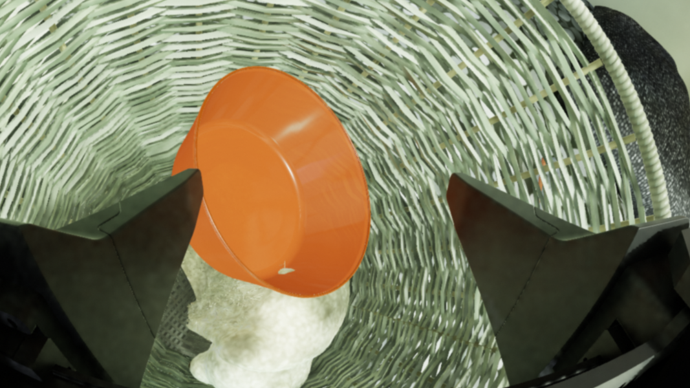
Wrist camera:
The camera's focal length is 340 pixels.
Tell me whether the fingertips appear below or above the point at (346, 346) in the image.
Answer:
Above.
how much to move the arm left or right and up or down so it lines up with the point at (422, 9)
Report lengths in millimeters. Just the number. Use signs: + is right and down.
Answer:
44, -59
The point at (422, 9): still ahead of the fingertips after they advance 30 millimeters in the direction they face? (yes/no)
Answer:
Yes.
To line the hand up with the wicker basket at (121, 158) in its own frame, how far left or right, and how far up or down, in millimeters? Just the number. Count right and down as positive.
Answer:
-126, 27
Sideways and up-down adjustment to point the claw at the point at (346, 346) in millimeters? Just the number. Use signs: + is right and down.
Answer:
23, 162
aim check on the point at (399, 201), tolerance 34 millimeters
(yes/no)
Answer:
No.
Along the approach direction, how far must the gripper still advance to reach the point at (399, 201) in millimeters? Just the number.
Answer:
79
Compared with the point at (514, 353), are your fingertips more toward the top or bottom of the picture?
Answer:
Top.
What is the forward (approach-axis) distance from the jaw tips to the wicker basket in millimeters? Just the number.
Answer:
76
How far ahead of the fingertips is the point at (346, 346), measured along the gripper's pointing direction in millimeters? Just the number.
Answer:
42
